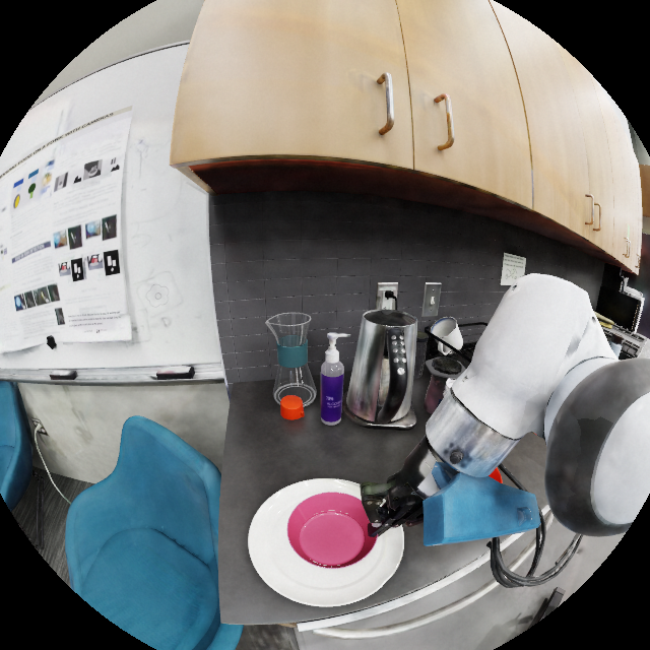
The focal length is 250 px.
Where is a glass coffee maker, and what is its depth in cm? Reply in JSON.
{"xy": [294, 330], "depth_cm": 52.9}
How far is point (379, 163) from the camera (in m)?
0.30
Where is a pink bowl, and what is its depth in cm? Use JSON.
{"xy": [346, 539], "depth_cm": 26.3}
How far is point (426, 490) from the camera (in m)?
0.18
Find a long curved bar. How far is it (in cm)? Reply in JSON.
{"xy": [420, 592], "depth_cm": 19.9}
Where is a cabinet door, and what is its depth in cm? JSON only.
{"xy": [565, 194], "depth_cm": 39.9}
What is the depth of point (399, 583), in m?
0.20
